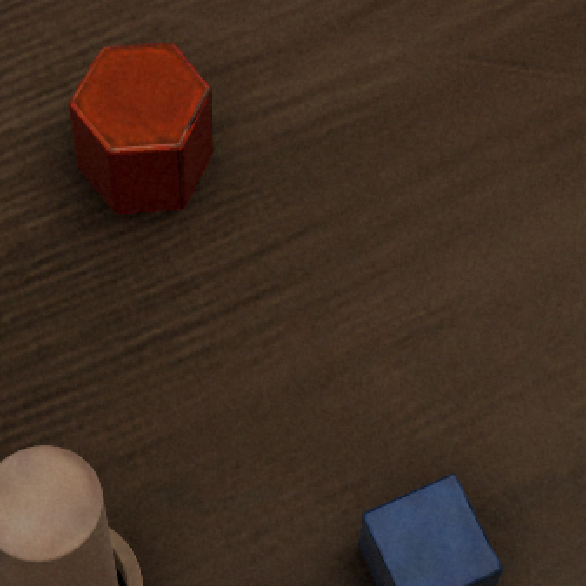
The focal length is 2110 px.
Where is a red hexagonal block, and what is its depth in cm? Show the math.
Pixel: (129, 127)
Endpoints: (136, 45), (146, 211)
Apparent size = sqrt((146 - 136)**2 + (211 - 45)**2) = 166 px
True size ~ 5.2 cm
Depth = focal length * true size / apparent size = 2110 * 5.2 / 166 = 66.1 cm
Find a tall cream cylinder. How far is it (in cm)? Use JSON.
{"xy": [61, 534], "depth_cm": 50.7}
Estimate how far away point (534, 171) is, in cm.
67.3
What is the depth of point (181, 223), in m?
0.651
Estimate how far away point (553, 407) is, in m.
0.633
